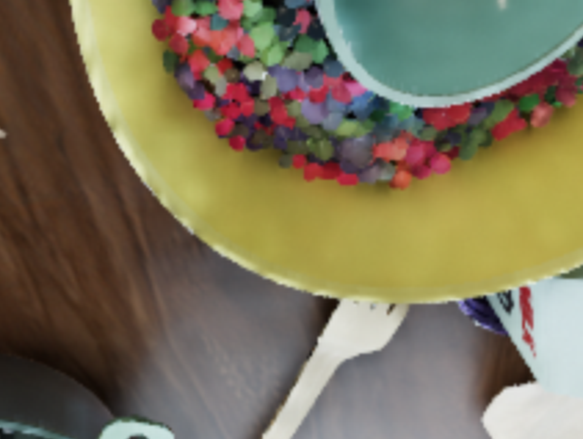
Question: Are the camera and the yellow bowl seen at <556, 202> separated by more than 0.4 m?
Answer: nope

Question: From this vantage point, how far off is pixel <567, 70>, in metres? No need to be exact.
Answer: 0.22 m

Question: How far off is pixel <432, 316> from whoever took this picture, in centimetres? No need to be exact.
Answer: 31 cm

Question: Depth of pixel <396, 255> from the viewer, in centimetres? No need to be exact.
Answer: 22 cm

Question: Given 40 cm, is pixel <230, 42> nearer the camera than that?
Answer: yep

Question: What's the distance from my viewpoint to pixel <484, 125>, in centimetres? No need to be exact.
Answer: 23 cm

